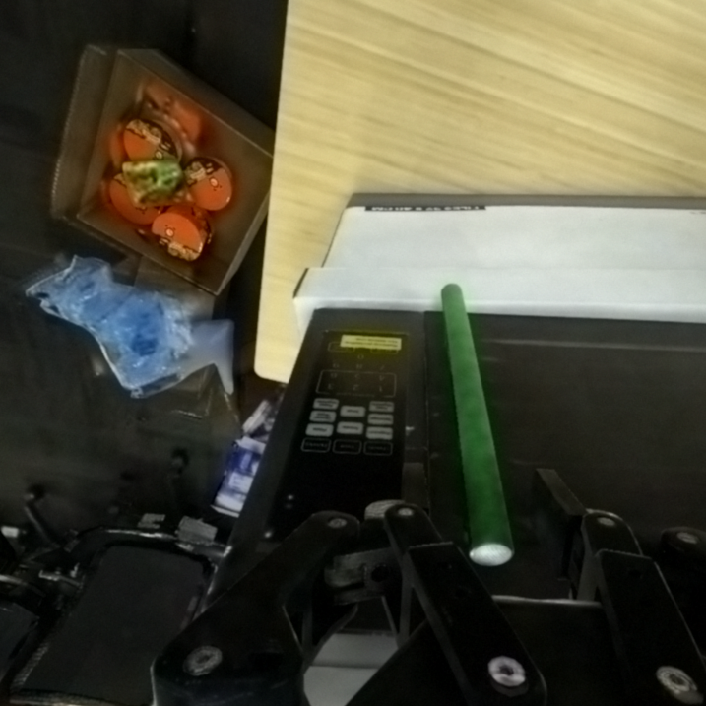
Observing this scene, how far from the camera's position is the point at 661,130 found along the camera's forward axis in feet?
1.768

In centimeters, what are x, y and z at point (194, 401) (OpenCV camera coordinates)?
(-66.6, 22.1, 194.1)

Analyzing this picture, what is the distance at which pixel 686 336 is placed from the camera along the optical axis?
304 millimetres

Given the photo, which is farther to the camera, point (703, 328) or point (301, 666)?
point (703, 328)

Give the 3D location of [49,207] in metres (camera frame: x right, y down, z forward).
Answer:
(-0.936, -0.437, 1.547)

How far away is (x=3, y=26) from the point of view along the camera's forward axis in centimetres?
130.3

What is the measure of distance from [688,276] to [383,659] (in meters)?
0.375

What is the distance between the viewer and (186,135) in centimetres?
137.6

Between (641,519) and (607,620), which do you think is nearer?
(607,620)

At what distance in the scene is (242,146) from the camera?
1.372 metres

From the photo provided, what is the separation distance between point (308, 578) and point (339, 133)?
587 millimetres

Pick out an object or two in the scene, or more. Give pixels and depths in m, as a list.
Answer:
- green food packet (161, 176): 1.346 m
- noodle bowl (214, 181): 1.358 m

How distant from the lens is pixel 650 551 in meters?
0.106

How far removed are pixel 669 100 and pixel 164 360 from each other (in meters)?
1.459

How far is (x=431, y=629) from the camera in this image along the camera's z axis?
0.077m

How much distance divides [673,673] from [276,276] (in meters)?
0.683

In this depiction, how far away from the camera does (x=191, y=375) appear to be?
64.13 inches

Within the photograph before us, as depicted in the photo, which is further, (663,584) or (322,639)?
(322,639)
